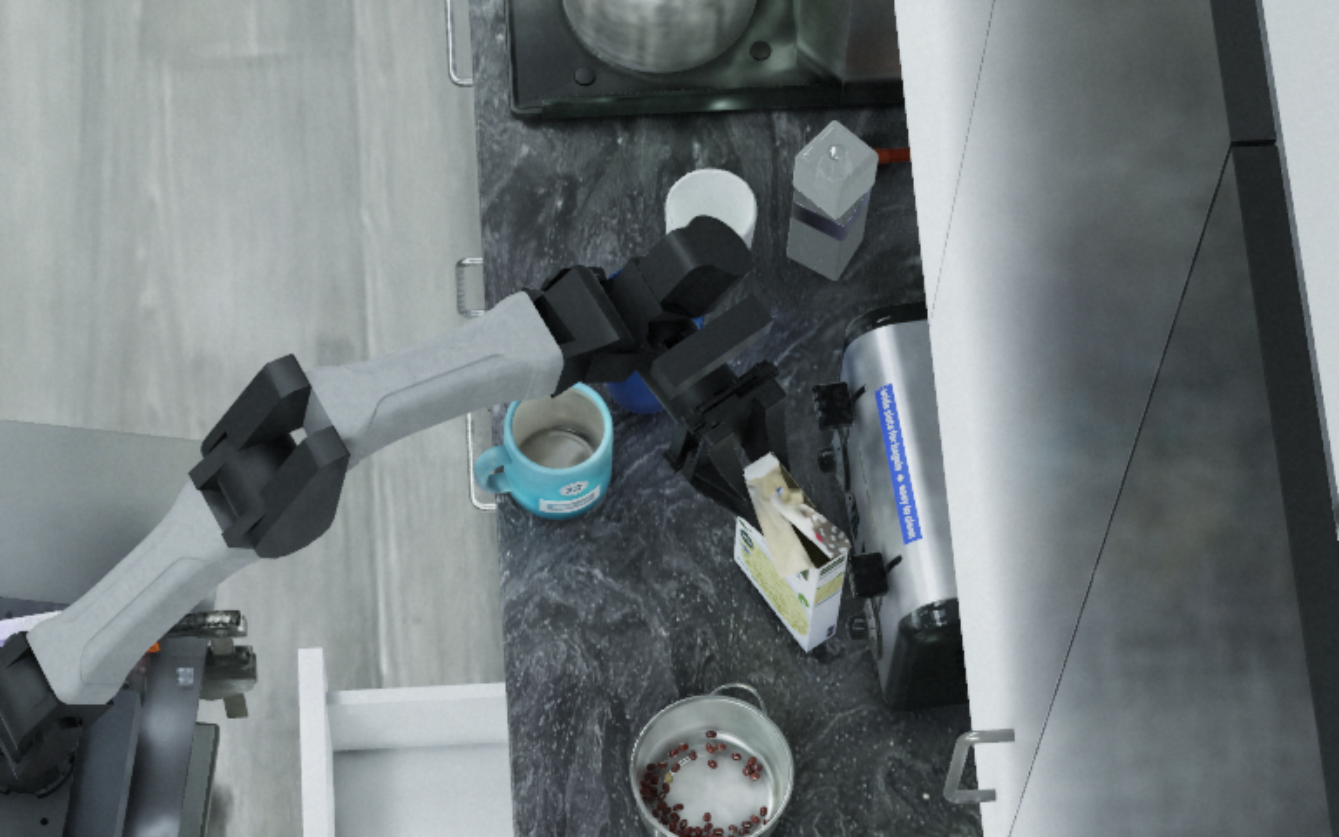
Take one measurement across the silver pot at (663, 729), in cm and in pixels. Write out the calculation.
True size: about 12.0 cm
Edge pixels: (631, 759), (793, 759)
Apparent size = 793 - 631 = 162 px
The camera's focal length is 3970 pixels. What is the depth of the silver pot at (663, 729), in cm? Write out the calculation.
Distance from the camera = focal length * true size / apparent size = 3970 * 12.0 / 162 = 294.1 cm
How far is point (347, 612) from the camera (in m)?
3.97
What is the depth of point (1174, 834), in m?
1.82
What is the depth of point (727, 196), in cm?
313.6
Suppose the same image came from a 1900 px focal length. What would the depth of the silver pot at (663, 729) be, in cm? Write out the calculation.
Distance from the camera = focal length * true size / apparent size = 1900 * 12.0 / 162 = 140.7 cm
